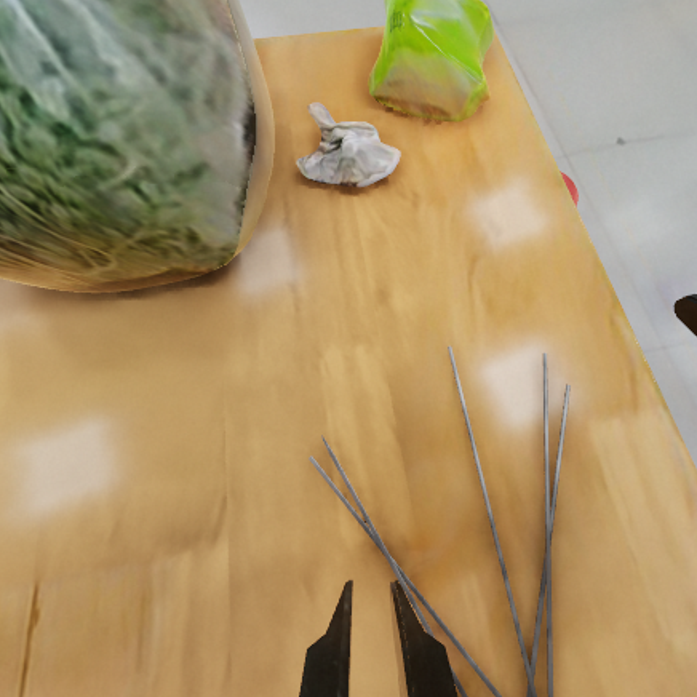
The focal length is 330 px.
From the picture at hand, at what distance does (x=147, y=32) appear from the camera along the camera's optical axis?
14.0cm

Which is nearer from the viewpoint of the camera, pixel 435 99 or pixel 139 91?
pixel 139 91

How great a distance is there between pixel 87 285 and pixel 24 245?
0.05 meters

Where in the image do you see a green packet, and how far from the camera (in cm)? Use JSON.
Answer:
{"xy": [461, 34], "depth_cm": 22.7}

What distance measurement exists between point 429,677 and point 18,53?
257 mm

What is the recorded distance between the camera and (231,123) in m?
0.17

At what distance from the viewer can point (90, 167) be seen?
136 mm

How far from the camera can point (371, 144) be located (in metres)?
0.23

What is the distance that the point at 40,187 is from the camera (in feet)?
0.45

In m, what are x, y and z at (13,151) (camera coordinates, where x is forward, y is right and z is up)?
(0.128, -0.138, 0.085)

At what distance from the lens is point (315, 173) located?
24.2 centimetres

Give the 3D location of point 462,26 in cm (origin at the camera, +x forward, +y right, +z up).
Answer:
(22.8, 9.4, 27.1)

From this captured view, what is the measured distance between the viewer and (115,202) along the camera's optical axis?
14.8cm

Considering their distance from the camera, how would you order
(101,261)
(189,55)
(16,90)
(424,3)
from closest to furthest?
(16,90) → (189,55) → (101,261) → (424,3)

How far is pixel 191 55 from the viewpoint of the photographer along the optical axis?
0.15m

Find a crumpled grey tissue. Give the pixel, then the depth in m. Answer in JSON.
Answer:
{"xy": [360, 149], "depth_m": 0.225}

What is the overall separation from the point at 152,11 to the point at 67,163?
0.09 meters

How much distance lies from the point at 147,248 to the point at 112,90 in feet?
0.24

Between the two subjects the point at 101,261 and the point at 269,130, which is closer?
the point at 101,261
